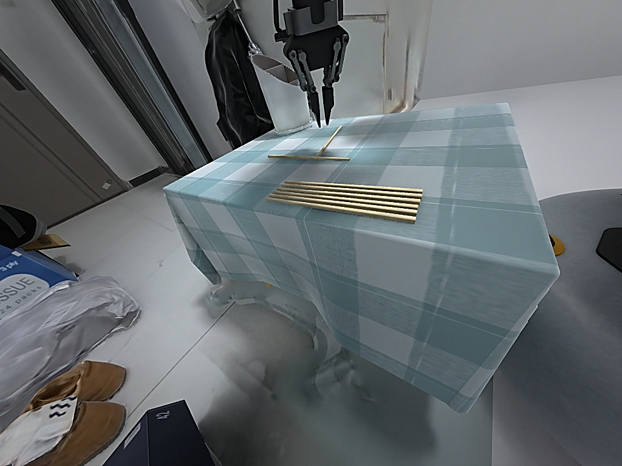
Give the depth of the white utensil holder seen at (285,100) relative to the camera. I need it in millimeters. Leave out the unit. 499
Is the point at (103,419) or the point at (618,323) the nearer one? point at (618,323)
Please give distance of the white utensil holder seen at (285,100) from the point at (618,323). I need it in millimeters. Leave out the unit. 685
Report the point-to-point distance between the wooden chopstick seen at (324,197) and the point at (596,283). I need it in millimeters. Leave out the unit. 402
